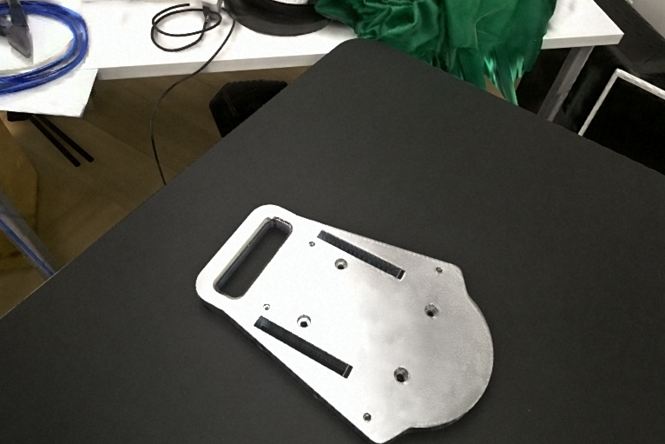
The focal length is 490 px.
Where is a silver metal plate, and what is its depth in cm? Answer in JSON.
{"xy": [408, 300], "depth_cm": 47.6}
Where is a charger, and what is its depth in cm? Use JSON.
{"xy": [213, 2], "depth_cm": 77.4}
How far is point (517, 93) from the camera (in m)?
1.816
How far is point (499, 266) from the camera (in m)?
0.538
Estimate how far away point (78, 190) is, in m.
1.437
